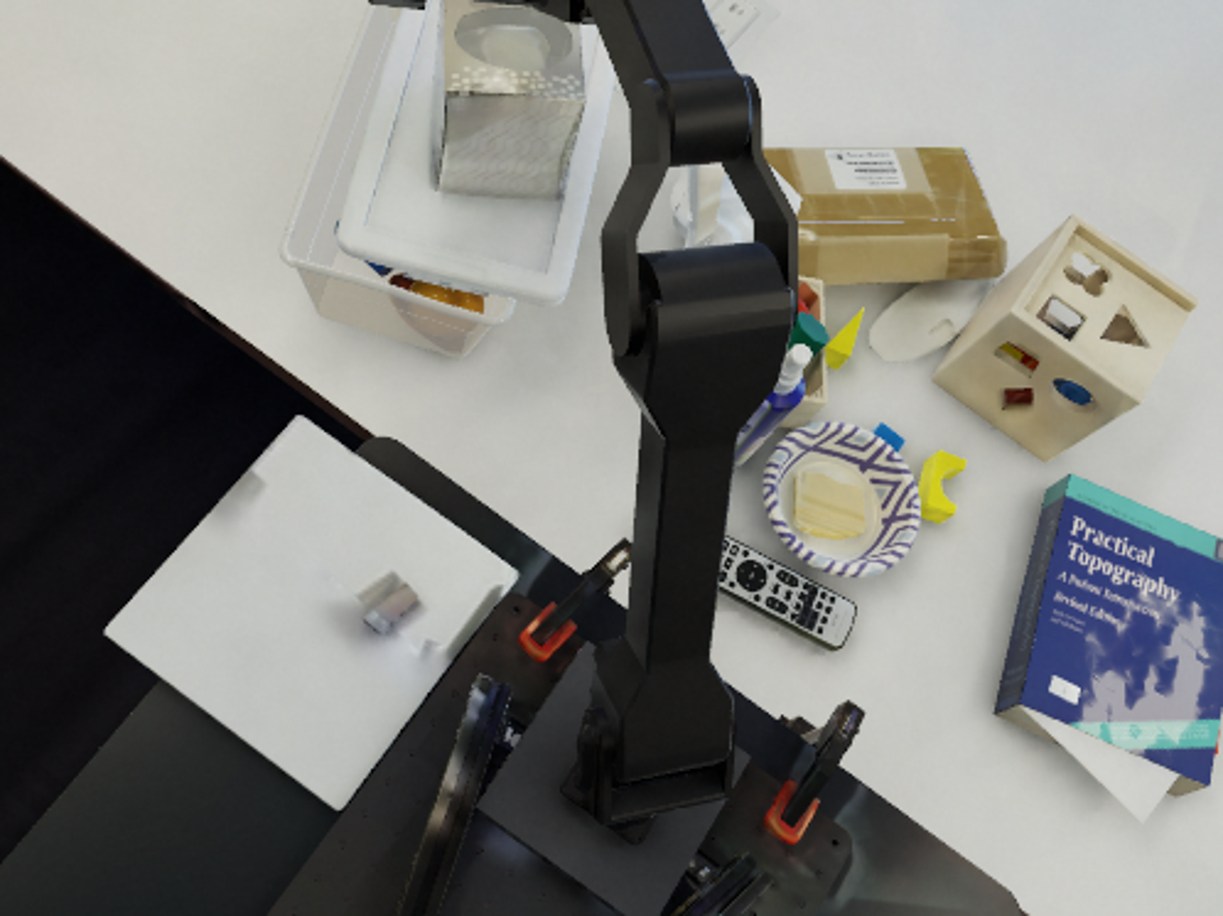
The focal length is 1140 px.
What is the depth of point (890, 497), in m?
1.07
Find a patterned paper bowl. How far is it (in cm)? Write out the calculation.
Pixel: (841, 448)
Endpoints: (782, 439), (900, 558)
Apparent span = √((900 − 782)² + (558 − 439)²) = 168 px
Actual span ≈ 15.0 cm
Depth = focal length × actual span ÷ apparent span = 1140 × 15.0 ÷ 168 = 101.8 cm
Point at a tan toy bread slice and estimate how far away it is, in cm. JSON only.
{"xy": [831, 499], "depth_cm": 106.6}
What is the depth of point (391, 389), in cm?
104.8
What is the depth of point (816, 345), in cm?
104.4
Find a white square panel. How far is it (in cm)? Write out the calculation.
Pixel: (364, 578)
Endpoints: (221, 722), (401, 486)
Apparent span = √((401 − 221)² + (722 − 486)²) = 297 px
Actual span ≈ 21.4 cm
Depth = focal length × actual span ÷ apparent span = 1140 × 21.4 ÷ 297 = 82.1 cm
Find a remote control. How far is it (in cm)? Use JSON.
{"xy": [764, 590], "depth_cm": 101.7}
